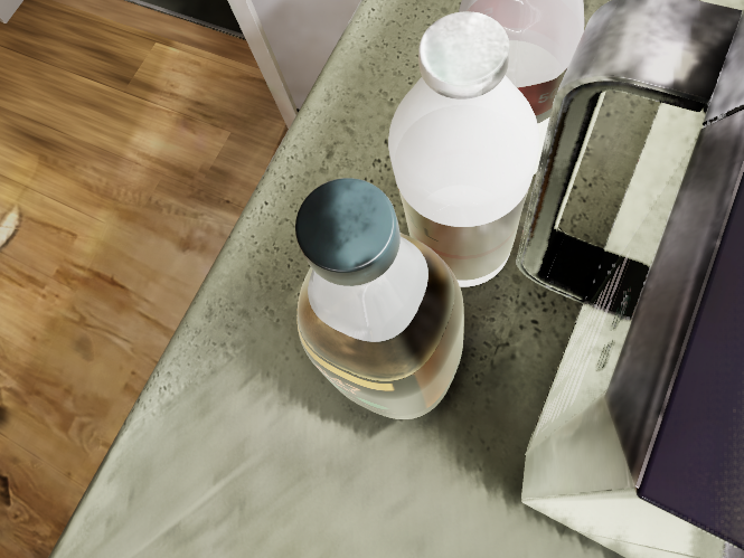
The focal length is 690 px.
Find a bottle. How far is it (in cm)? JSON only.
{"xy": [386, 367], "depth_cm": 29.3}
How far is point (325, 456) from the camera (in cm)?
39.9
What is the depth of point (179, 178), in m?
1.52
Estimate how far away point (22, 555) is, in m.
1.24
